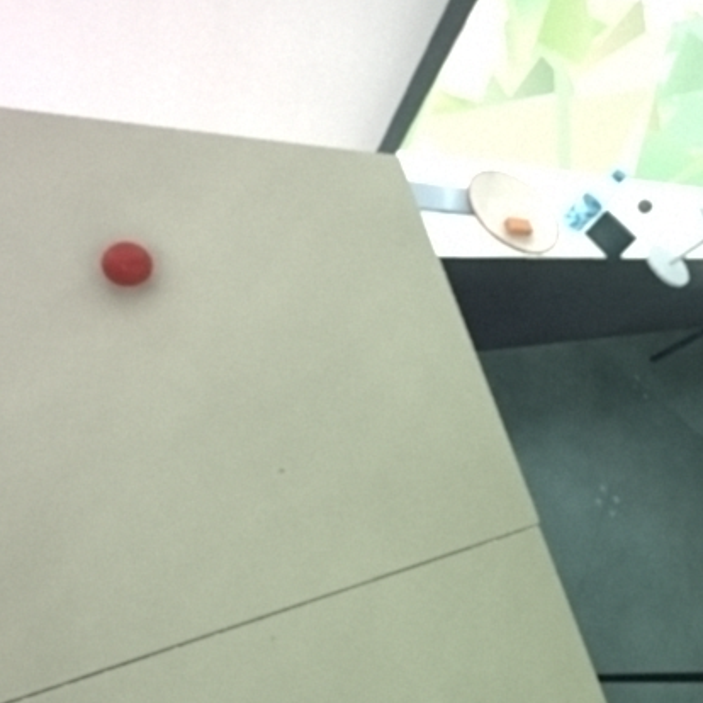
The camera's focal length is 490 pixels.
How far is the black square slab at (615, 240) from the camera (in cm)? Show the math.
True span ≈ 9.6 cm
Edge pixels: (596, 220), (626, 251)
Apparent span = √((626 − 596)² + (251 − 220)²) = 43 px
Distance = focal length × true span ÷ apparent span = 490 × 9.6 ÷ 43 = 109.4 cm
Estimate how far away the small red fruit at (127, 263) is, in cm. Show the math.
True span ≈ 3.1 cm
Edge pixels: (127, 241), (127, 286)
Apparent span = 286 − 241 = 45 px
Distance = focal length × true span ÷ apparent span = 490 × 3.1 ÷ 45 = 33.8 cm
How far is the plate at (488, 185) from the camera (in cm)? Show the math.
True span ≈ 23.0 cm
Edge pixels: (471, 178), (555, 245)
Apparent span = √((555 − 471)² + (245 − 178)²) = 107 px
Distance = focal length × true span ÷ apparent span = 490 × 23.0 ÷ 107 = 105.3 cm
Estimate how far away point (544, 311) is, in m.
1.364
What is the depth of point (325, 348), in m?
0.393
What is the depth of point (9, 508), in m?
0.266
